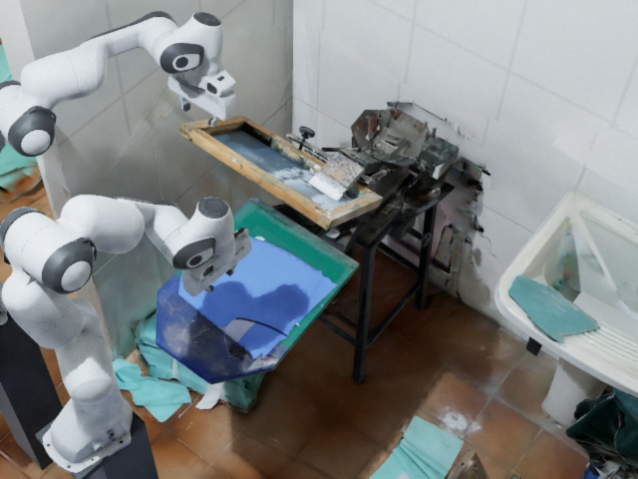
**Estimate depth: the teal cloth located at (548, 313).
A. 4.82 m B. 15.54 m C. 8.66 m D. 2.68 m**
D. 2.68 m

**Estimate depth: the point at (574, 379).
A. 3.18 m B. 1.78 m**
A. 3.18 m

**Estimate depth: the point at (629, 52).
A. 1.70 m B. 2.49 m**
B. 2.49 m

**Estimate depth: the point at (154, 427).
A. 2.25 m B. 4.96 m C. 1.51 m D. 3.34 m**
D. 3.34 m

**Estimate depth: the point at (331, 167).
A. 2.59 m B. 4.62 m**
A. 2.59 m

**Estimate depth: the point at (240, 125).
A. 5.17 m B. 2.73 m**
B. 2.73 m

**So how far away from us is the point at (445, 49) in this picture?
A. 1.61 m B. 2.89 m**
B. 2.89 m

**Are the camera and the point at (610, 156) separated by more than 7 m?
A. Yes B. No**
B. No

